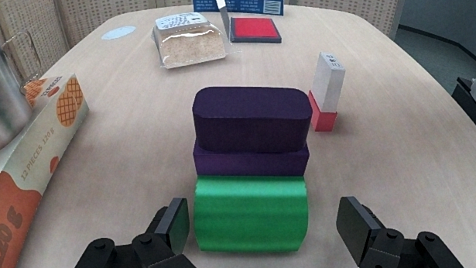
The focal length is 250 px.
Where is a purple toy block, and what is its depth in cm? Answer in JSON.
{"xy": [268, 113], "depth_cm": 11.7}
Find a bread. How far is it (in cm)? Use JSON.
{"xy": [190, 43], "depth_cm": 29.2}
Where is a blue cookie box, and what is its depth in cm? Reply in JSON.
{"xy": [256, 6], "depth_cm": 49.0}
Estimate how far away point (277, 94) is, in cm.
12.9
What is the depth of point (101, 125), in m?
0.23
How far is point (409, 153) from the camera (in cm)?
21.3
